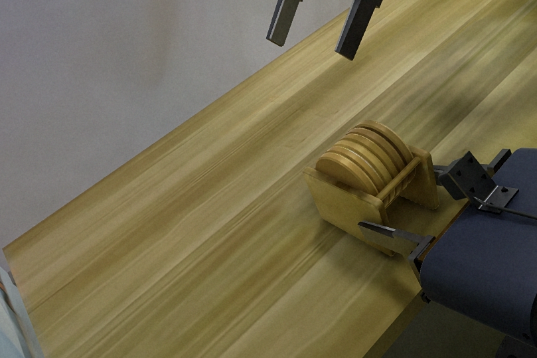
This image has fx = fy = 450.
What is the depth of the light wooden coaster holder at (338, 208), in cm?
46.9
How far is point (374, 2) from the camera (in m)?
0.374
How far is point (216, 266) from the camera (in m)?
0.484
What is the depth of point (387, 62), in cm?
70.0
